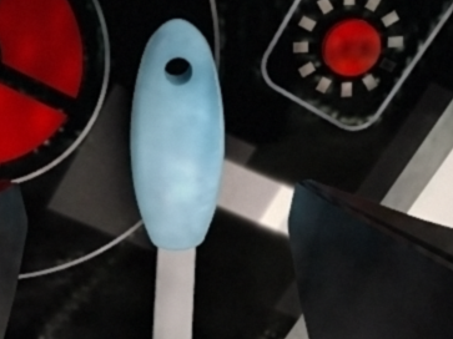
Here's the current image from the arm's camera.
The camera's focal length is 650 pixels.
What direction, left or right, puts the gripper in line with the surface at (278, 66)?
right

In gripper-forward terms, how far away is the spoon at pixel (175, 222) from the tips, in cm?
approximately 1.4 cm

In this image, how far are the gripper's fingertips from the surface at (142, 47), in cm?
approximately 3.9 cm

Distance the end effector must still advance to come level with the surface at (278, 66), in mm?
approximately 37 mm

